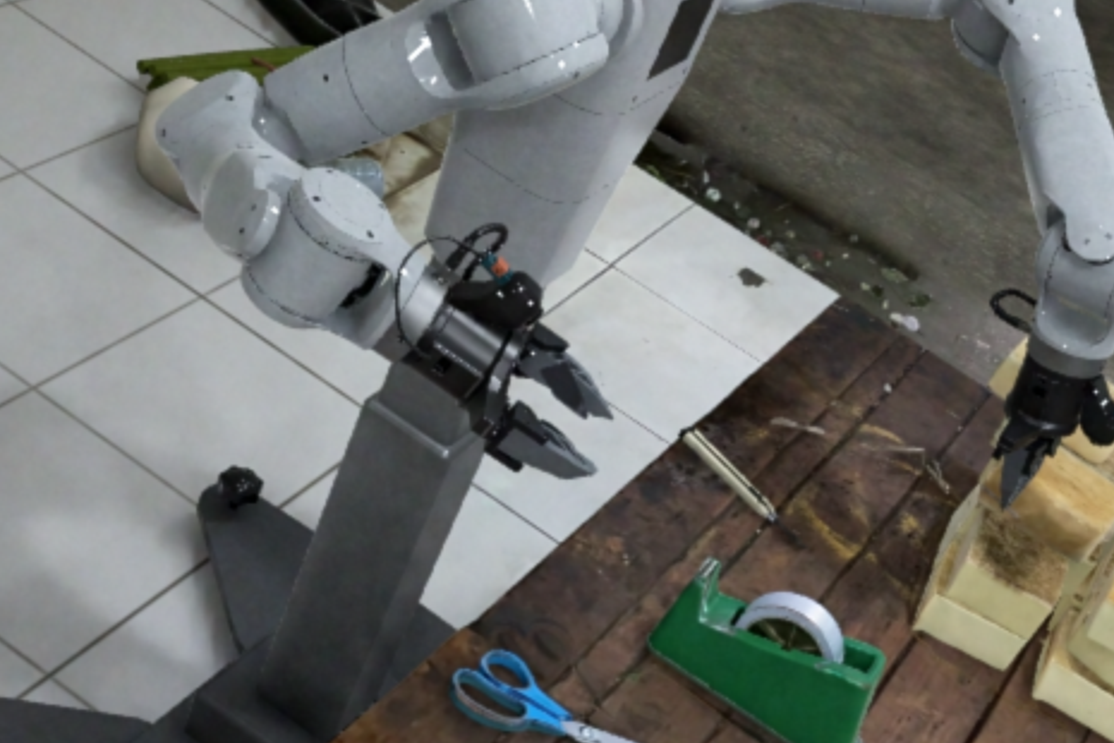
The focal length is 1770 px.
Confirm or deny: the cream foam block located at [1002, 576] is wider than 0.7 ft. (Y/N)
N
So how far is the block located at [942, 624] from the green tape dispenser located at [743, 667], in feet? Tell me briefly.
Roughly 1 ft.
